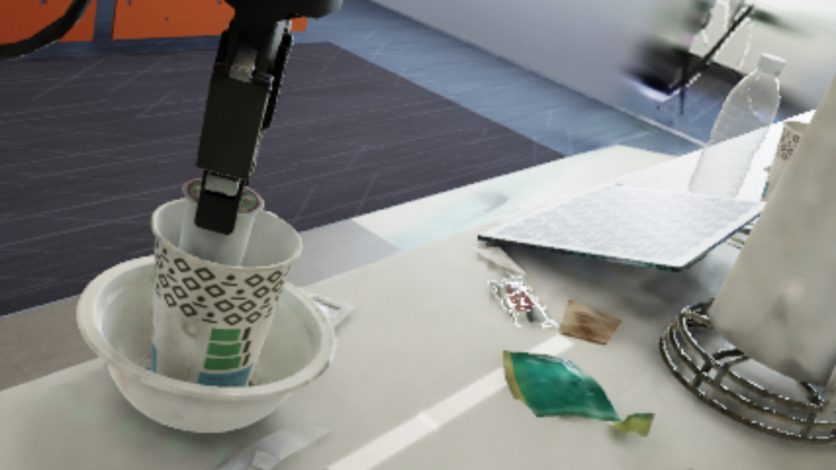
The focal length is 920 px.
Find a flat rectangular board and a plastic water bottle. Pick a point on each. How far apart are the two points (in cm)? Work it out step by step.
Flat rectangular board: at (652, 235), depth ≈ 88.6 cm
Plastic water bottle: at (752, 124), depth ≈ 110.9 cm
Offset in the image plane ≈ 23.8 cm
Depth offset = 110.9 - 88.6 = 22.3 cm
Total distance = √(offset in the image plane² + depth offset²) = √(23.8² + 22.3²) = 32.6 cm
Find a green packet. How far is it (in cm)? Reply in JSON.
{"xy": [558, 376], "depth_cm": 68.9}
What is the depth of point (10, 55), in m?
0.331
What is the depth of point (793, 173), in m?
0.700
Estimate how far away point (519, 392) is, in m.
0.682
